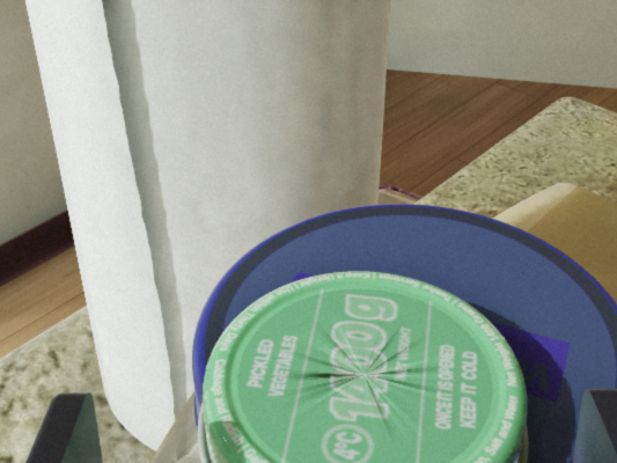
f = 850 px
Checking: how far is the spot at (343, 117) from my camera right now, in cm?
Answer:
30.2 centimeters
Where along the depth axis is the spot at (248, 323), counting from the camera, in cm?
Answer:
19.5 centimeters
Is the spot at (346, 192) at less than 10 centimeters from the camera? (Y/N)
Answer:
N
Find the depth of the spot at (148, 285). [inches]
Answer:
12.9 inches
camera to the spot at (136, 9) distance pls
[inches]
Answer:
10.3 inches
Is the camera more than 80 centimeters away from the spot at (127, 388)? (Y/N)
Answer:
N
